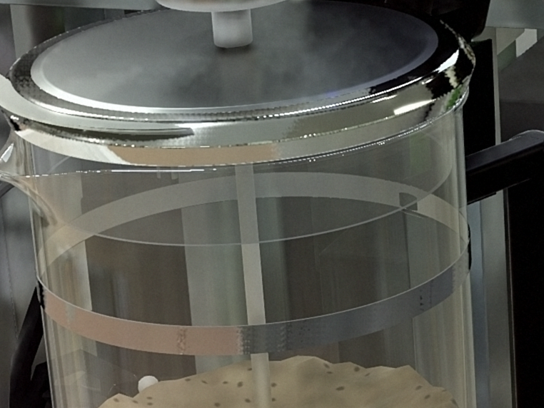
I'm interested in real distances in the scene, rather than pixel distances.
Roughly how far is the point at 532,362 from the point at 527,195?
43 millimetres

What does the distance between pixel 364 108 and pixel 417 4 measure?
0.348ft

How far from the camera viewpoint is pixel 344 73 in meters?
0.46

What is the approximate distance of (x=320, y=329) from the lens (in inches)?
17.90

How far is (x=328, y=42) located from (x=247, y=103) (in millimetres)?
41

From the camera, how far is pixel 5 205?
2.20 m

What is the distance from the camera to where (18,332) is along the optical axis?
2242 mm

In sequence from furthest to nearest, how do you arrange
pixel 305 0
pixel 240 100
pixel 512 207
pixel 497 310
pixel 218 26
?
pixel 497 310
pixel 512 207
pixel 305 0
pixel 218 26
pixel 240 100

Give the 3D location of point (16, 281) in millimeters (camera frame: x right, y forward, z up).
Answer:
(-245, 2233, -74)

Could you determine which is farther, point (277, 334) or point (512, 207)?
point (512, 207)

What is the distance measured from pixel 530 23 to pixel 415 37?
4.732ft

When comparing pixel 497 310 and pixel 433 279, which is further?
pixel 497 310

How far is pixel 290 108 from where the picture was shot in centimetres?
44.2

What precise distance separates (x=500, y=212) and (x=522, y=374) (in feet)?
4.82

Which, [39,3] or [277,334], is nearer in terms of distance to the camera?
[277,334]

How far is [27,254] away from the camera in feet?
7.37

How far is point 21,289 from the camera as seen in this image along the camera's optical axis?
88.23 inches

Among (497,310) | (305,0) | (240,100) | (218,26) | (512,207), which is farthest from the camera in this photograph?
(497,310)

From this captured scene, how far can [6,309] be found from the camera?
7.330 feet

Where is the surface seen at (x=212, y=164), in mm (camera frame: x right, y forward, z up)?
(-11, 440, 7)

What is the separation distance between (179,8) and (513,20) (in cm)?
146.6

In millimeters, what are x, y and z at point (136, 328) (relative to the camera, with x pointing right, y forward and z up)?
(-27, 459, -25)

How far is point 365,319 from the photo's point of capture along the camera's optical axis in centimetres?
45.8
